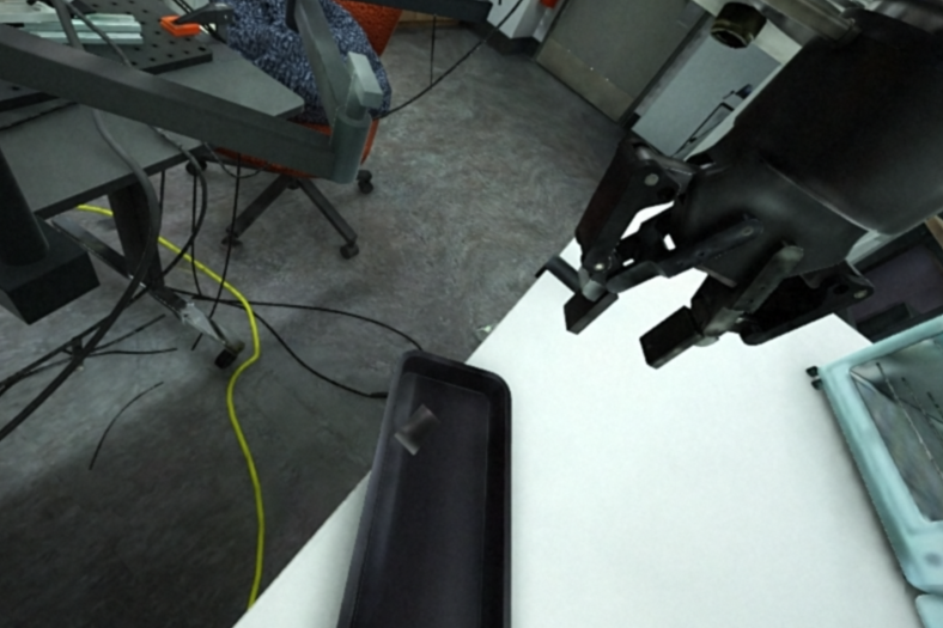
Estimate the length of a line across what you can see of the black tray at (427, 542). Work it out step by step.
Actual size ≈ 12.1 cm
Edges: (356, 535), (512, 537)
Apparent size = √((512 - 356)² + (537 - 535)²) = 156 px
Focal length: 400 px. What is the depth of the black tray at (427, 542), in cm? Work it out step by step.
Distance = focal length × actual size / apparent size = 400 × 12.1 / 156 = 31.0 cm
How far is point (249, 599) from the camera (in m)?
0.816
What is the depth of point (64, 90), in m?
0.227
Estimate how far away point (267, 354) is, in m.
1.125
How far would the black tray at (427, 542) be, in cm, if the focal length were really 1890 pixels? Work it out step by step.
Distance = focal length × actual size / apparent size = 1890 × 12.1 / 156 = 146.6 cm
